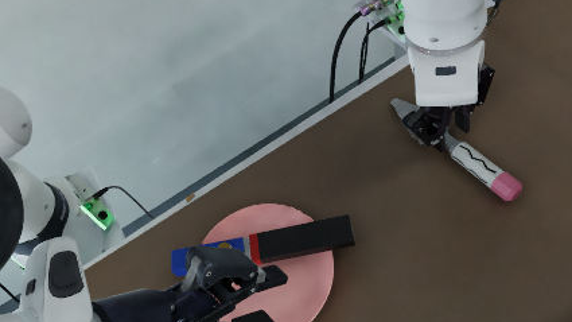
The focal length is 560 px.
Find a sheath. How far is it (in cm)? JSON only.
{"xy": [322, 233], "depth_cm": 73.5}
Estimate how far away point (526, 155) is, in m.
0.767
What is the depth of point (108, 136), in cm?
151.7
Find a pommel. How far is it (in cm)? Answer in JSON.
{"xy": [505, 181], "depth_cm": 72.4}
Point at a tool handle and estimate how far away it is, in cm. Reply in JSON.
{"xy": [483, 165], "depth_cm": 74.7}
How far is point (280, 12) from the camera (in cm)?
152.2
